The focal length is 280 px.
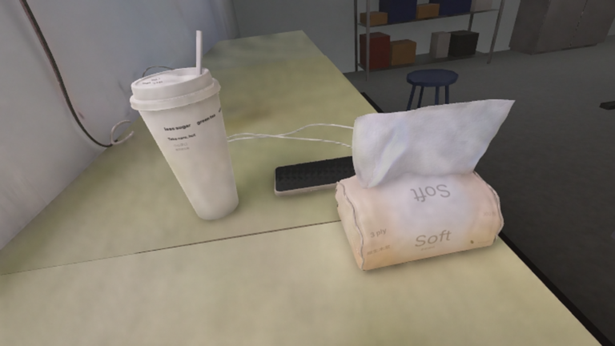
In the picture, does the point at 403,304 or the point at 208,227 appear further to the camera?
the point at 208,227

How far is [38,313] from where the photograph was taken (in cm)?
28.1

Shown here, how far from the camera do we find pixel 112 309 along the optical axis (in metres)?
0.276

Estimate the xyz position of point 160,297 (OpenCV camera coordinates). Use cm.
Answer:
(-14.7, 12.4, 28.1)

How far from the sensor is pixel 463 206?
0.861 feet

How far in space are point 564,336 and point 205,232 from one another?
1.168ft

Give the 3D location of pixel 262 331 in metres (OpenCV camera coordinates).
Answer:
(-0.039, 0.136, 0.242)

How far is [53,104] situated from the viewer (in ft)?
1.606

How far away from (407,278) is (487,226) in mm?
91

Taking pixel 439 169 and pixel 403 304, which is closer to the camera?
pixel 403 304

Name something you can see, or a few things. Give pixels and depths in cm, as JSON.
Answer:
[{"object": "white paper cup", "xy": [202, 166], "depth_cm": 32.3}]

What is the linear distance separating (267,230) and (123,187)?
11.26 inches

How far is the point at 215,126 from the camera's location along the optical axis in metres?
0.316

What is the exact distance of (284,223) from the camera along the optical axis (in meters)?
0.354

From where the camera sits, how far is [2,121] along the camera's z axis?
39.8cm

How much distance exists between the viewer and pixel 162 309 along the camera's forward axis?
10.63 inches

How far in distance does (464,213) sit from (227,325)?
0.238 m

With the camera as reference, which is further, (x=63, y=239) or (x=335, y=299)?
(x=63, y=239)
